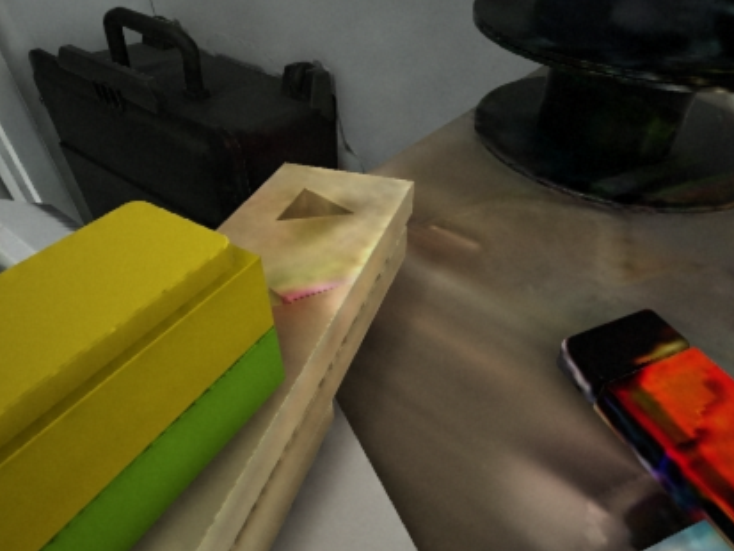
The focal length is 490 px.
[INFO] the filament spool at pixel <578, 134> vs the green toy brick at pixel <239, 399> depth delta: 19.5 centimetres
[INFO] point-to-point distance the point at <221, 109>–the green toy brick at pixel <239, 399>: 69.4 centimetres
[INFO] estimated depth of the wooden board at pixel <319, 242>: 16.0 centimetres
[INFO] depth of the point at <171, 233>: 9.2 centimetres
